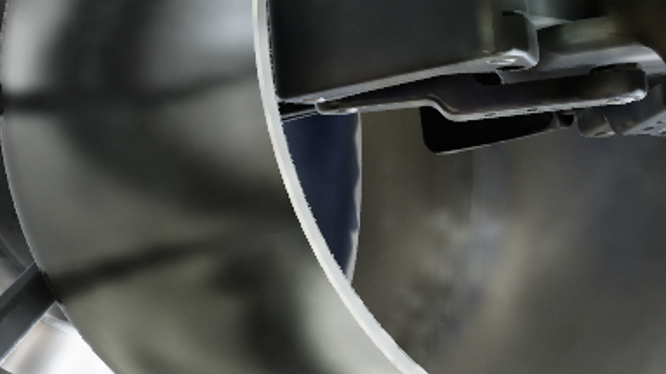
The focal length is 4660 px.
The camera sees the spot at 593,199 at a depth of 1.094 meters.
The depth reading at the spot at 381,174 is 1.104 meters.
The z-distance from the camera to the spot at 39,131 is 1.008 meters.
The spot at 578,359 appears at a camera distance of 1.062 meters.
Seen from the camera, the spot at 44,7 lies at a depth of 1.011 meters.
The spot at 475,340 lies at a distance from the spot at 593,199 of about 0.043 meters.
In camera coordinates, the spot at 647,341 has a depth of 1.052 meters.
